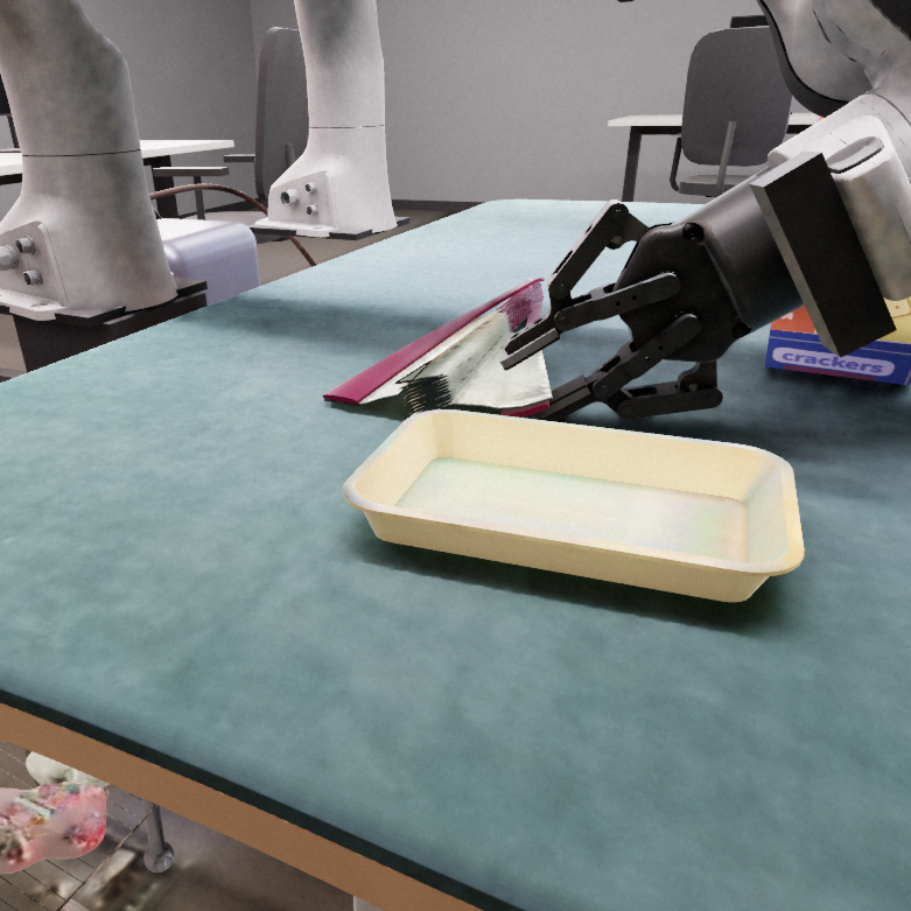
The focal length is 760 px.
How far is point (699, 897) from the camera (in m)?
0.20
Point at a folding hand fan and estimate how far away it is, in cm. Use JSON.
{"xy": [450, 372], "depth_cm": 47.9}
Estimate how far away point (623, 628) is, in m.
0.30
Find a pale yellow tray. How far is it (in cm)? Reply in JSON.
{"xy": [685, 533], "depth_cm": 35.3}
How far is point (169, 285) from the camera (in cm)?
79.1
